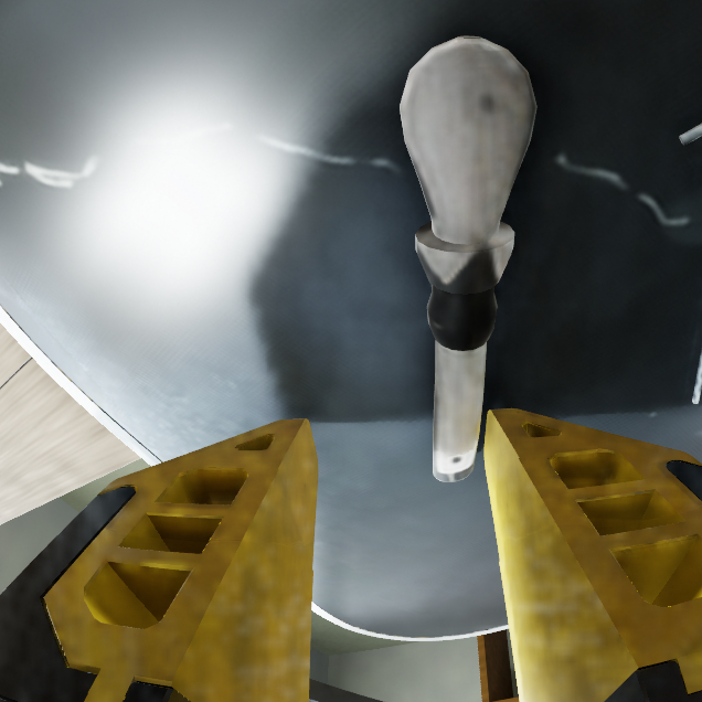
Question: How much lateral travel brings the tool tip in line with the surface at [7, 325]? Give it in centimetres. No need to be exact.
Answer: left by 8 centimeters

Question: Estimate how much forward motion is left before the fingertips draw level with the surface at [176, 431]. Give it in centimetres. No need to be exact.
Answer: approximately 1 centimeter

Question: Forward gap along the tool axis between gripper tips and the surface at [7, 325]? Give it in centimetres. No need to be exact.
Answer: approximately 1 centimeter

